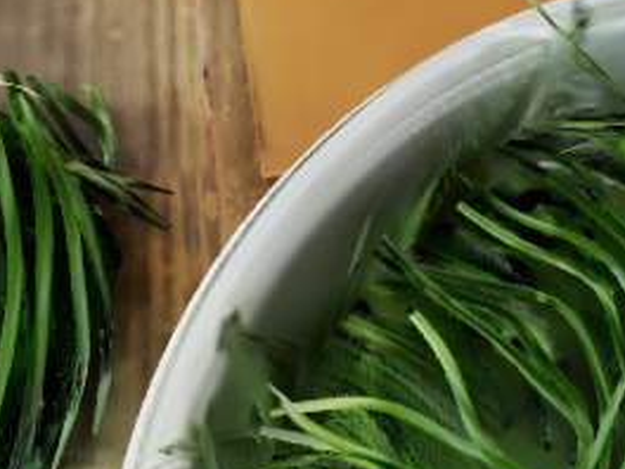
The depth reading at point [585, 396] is 51 centimeters.
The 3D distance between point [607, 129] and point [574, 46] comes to 4 centimeters.
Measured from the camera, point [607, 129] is 53 centimeters away.
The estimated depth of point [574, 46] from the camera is 51 centimeters.
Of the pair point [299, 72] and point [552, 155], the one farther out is point [299, 72].
